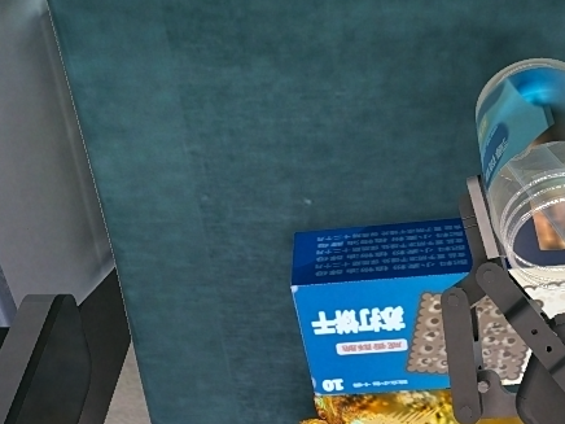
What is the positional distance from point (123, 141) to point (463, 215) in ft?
0.703

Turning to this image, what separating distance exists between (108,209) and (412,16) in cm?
22.2

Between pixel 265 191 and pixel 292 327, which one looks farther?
pixel 292 327

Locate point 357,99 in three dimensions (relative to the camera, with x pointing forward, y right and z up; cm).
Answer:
(46.0, 4.1, 6.2)

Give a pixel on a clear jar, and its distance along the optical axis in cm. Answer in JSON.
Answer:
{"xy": [538, 145], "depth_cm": 33.9}

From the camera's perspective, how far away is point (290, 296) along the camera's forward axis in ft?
1.826

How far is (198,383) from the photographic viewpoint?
61.8cm

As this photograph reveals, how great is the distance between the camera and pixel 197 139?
1.599ft

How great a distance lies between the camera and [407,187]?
493mm

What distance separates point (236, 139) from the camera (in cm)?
48.5

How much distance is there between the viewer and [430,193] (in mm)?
494

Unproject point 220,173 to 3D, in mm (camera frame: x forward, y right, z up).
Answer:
(500, -36, 23)

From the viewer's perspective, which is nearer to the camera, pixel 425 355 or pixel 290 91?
pixel 290 91

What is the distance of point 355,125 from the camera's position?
1.544 feet

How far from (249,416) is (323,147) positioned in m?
0.249

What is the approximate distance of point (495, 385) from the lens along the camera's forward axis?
36.3 centimetres

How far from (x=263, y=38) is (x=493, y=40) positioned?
120mm

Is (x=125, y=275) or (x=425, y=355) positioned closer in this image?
(x=425, y=355)
